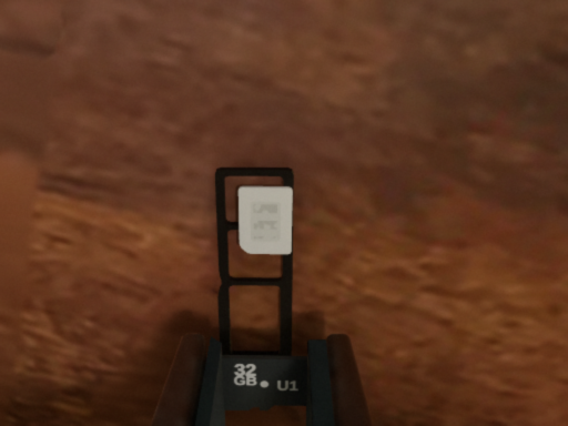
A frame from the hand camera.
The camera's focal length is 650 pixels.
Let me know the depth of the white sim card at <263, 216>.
around 0.110 m
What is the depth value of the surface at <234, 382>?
around 0.108 m
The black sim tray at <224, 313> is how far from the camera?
around 0.120 m
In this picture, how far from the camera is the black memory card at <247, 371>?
around 0.108 m
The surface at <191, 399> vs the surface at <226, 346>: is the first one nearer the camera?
yes
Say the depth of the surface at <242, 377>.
around 0.108 m
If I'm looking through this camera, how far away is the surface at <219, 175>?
around 0.109 m
